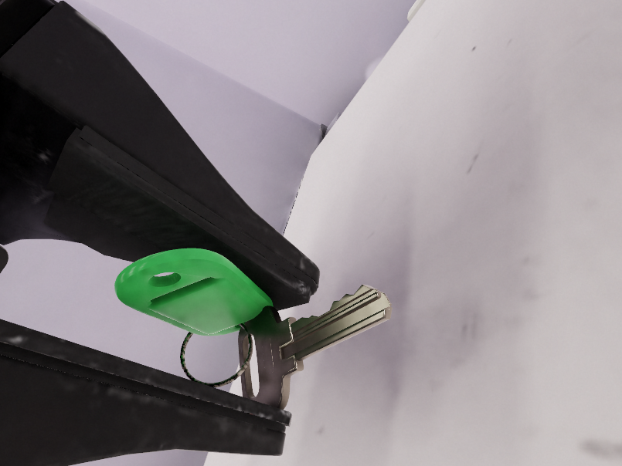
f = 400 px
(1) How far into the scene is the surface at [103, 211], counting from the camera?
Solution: 88 mm
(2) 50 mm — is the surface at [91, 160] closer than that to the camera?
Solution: no
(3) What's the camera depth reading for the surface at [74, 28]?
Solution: 76 mm
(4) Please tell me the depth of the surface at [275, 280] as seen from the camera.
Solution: 93 mm
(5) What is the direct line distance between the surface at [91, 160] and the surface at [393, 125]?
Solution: 170 mm
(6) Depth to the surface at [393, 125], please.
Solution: 213 mm
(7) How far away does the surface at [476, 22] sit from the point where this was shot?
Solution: 171 mm
